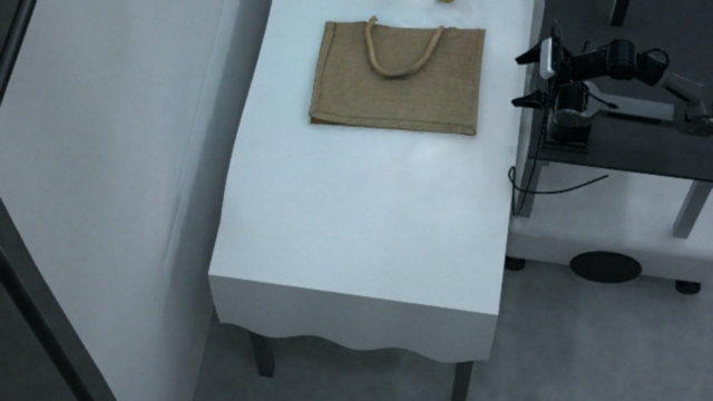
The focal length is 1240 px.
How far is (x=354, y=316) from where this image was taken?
9.157 ft

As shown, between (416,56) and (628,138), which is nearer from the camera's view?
(628,138)

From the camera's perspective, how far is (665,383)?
338.4 cm

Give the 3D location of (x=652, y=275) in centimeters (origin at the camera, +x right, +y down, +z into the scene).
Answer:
(82.0, 20.8, 344.3)

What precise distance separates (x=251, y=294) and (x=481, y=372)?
2.900ft

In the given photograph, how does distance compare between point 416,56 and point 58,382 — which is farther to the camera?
point 58,382

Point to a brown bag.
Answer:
(421, 96)

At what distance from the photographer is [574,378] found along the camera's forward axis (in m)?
3.40

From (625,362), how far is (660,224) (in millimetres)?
397

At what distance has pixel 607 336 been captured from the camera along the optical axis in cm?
345.1

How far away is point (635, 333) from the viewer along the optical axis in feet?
11.33

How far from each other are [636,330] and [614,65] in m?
1.20

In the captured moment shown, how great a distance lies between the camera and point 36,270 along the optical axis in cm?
357.4

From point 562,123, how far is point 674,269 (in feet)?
2.96

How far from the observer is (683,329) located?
11.345 feet

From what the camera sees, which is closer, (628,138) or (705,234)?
(628,138)

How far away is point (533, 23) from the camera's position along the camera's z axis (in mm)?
3955

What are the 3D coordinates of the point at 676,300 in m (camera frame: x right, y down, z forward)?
(0.902, 0.281, 3.499)
